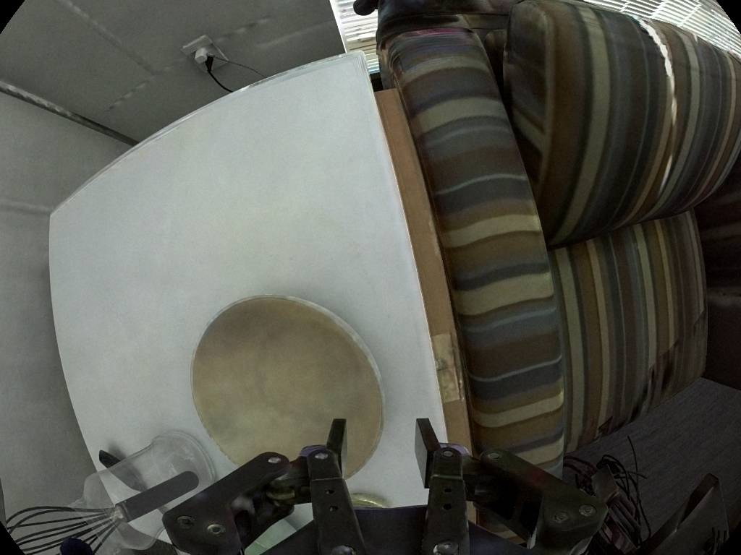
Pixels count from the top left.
> How much more forward travel do the fingers need to be level with point x=328, y=410, in cm? Answer in JSON.
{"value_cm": 10.0}
> Which is nearer the gripper: point x=619, y=159, or point x=441, y=376? Answer in JSON.
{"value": "point x=441, y=376"}
> Estimate the left/right move needed to align the gripper with point x=328, y=410. Use cm. Answer in JSON. Use signs: + is left.
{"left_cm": 4.4}
